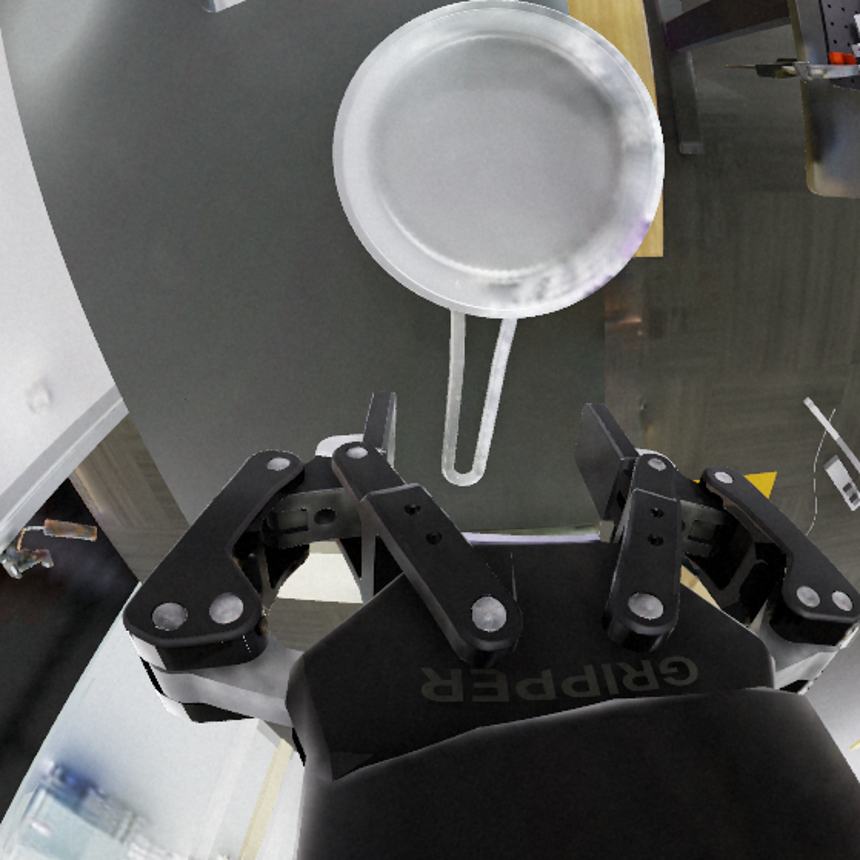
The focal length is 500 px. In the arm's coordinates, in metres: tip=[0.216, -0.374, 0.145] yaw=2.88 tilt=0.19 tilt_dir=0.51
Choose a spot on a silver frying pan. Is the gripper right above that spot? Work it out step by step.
Silver frying pan: pixel (453, 130)
Where the gripper would land: (488, 332)
Offset right in the image: about -0.023 m
Offset up in the image: about 0.089 m
Image right, in the arm's axes = (cos(yaw), sin(yaw)) = (cos(2.88), sin(2.88)) = (-0.966, 0.259)
Image up, in the arm's axes = (-sin(yaw), cos(yaw)) = (-0.259, -0.966)
Move = offset right * image right + offset up * image up = -0.023 * (-0.966, 0.259) + 0.089 * (-0.259, -0.966) = (-0.001, -0.092) m
New position = tip + move = (0.216, -0.374) + (-0.001, -0.092) = (0.215, -0.466) m
Length of the move = sqrt((-0.001)^2 + (-0.092)^2) = 0.092 m
Lined up (within 0.02 m)? 0.092 >= 0.02, so no
